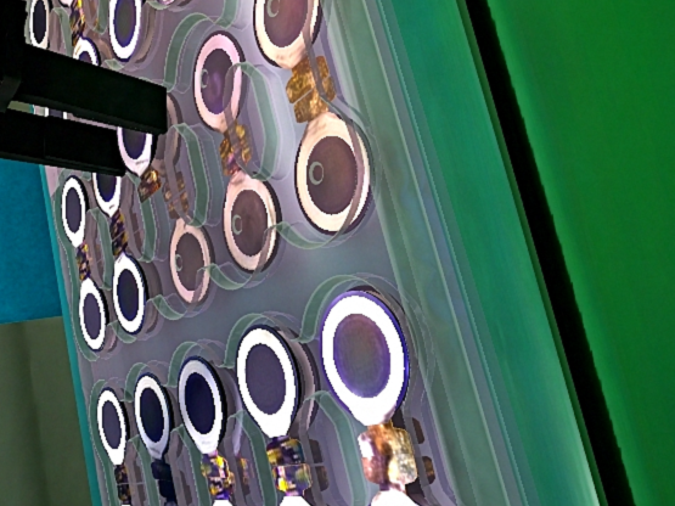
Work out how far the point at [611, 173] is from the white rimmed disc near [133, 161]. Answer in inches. 9.0
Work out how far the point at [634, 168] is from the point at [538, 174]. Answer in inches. 1.2
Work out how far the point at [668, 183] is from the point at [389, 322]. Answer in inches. 3.5
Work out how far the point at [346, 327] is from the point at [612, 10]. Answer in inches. 4.9
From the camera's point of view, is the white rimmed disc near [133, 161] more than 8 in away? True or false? True
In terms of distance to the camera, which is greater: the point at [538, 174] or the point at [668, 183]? point at [538, 174]
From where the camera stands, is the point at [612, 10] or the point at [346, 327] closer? point at [612, 10]
